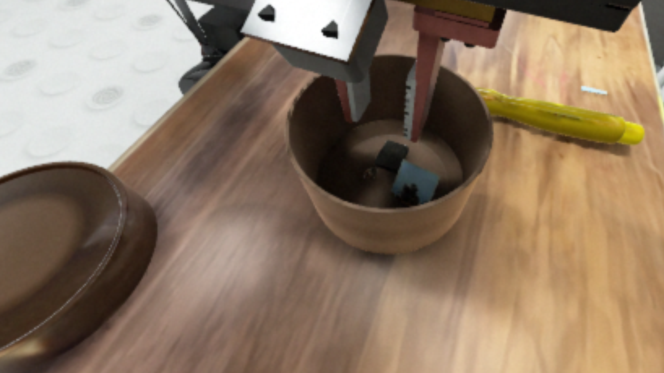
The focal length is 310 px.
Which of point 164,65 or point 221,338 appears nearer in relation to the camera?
point 221,338

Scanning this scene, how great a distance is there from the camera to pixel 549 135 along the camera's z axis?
0.190 metres

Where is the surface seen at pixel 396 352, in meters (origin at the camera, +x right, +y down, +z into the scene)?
(0.034, 0.077, 0.152)

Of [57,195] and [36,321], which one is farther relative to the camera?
[57,195]

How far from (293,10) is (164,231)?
0.170m

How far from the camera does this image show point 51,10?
1.288 meters

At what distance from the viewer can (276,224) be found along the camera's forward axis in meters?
0.196

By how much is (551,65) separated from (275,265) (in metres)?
0.261

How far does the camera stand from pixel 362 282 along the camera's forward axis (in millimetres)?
170

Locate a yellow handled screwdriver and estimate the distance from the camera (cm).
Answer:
(583, 120), 16.9 cm

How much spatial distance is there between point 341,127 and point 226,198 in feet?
0.269

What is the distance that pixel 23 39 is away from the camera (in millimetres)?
1207

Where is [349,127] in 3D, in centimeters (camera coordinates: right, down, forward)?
(1.6, -4.0, 20.7)

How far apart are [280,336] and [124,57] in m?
1.199

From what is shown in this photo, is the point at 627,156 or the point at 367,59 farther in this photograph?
the point at 627,156

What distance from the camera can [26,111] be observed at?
102.1cm

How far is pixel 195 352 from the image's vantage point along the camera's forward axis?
0.172m

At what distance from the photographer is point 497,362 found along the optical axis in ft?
0.458
